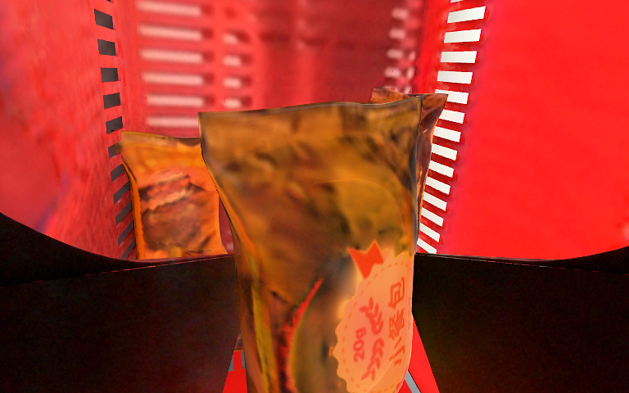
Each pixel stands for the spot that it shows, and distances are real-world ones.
the point at (161, 97) / the point at (602, 62) distance: 26.7 cm
the point at (495, 121) / the point at (86, 47) distance: 24.7 cm
the point at (98, 74) / the point at (69, 50) distance: 3.1 cm
the point at (602, 62) observed depth: 18.1 cm
the point at (495, 121) or the point at (86, 47) farther away: The point at (495, 121)
